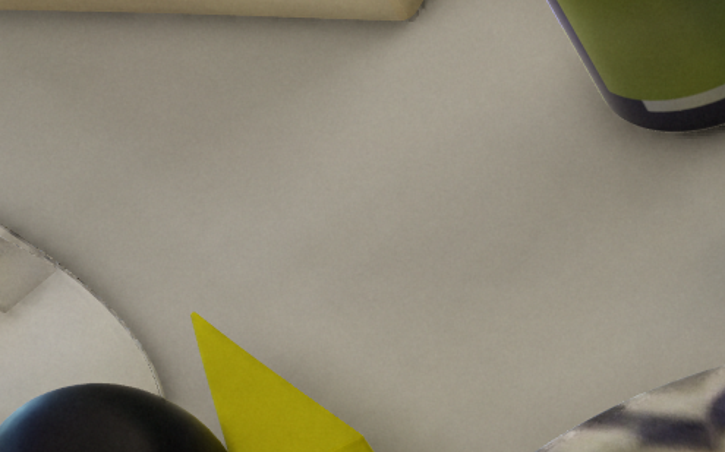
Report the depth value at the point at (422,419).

63.8 cm

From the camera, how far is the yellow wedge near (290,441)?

60.3 cm

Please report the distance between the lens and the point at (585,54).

65.6 cm

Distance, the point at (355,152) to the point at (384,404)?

7.5 cm

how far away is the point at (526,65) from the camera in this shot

69.7 cm

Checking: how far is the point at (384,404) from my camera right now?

64.6 cm

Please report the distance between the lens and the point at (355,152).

70.2 cm

